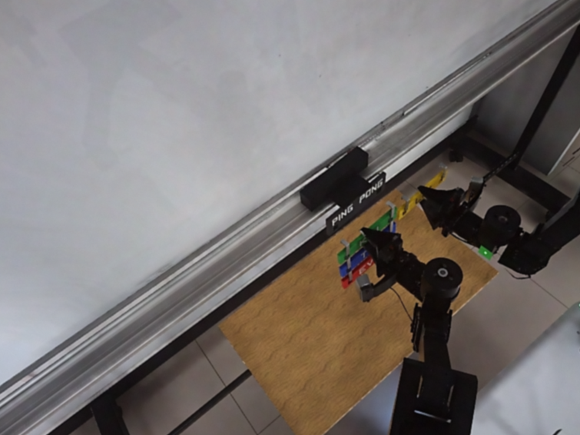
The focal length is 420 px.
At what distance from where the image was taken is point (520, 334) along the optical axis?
1593 millimetres

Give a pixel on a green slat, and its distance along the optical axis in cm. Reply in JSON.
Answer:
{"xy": [359, 240], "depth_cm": 83.6}

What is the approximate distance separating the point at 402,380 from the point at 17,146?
0.497 meters

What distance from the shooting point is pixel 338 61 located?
2.169ft

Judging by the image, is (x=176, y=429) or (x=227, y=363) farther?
(x=227, y=363)

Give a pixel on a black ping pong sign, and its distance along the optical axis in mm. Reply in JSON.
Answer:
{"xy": [336, 186], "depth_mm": 837}

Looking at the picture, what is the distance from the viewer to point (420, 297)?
763 millimetres

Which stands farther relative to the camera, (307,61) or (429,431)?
(307,61)

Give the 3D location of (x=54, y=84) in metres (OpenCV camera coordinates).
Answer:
(-0.230, -0.130, 0.412)

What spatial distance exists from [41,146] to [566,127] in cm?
192.0

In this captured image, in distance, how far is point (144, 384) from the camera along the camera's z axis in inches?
65.17

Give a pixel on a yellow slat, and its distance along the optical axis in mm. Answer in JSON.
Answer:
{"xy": [410, 203], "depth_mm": 935}

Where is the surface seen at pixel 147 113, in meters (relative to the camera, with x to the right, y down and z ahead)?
(-0.169, -0.124, 0.503)

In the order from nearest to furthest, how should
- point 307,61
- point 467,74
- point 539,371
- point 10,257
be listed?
1. point 10,257
2. point 307,61
3. point 539,371
4. point 467,74

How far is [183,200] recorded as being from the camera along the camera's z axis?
2.145 feet

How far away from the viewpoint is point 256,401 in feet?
5.165

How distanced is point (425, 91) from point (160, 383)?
1.423 m

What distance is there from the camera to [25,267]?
0.544 m

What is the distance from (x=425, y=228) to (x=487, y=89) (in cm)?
39.5

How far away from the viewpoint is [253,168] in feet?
2.330
